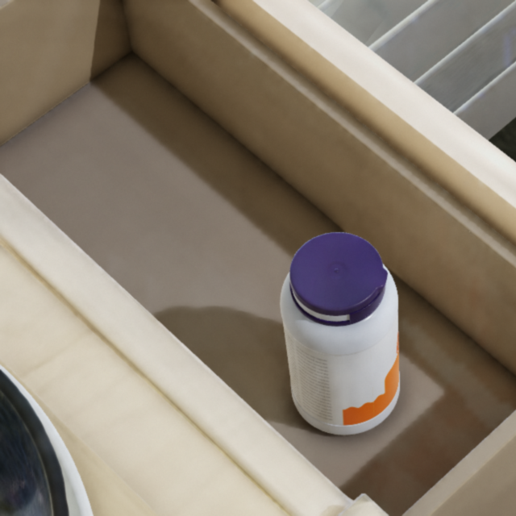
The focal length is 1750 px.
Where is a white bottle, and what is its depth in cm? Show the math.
Location: (355, 376)
Opposite edges: (287, 356), (398, 347)
Size in pixels = √((398 − 287)² + (356 − 347)²) = 111 px
Real size ≈ 4.8 cm
Distance = focal length × real size ÷ size in pixels = 1750 × 4.8 ÷ 111 = 75.7 cm
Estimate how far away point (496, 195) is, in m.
0.74
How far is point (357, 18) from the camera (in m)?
1.10
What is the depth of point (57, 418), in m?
0.61
